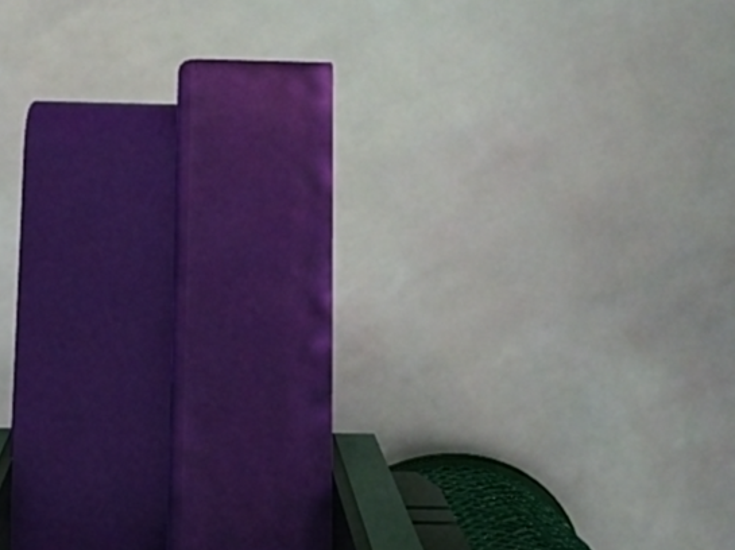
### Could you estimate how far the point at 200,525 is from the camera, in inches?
5.4 inches

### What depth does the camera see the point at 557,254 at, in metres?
0.335 metres

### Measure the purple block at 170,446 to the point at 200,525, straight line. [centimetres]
0.9 centimetres

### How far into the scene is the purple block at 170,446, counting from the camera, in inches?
5.4 inches

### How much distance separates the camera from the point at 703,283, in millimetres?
347 millimetres

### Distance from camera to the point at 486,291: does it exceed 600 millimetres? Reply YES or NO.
NO

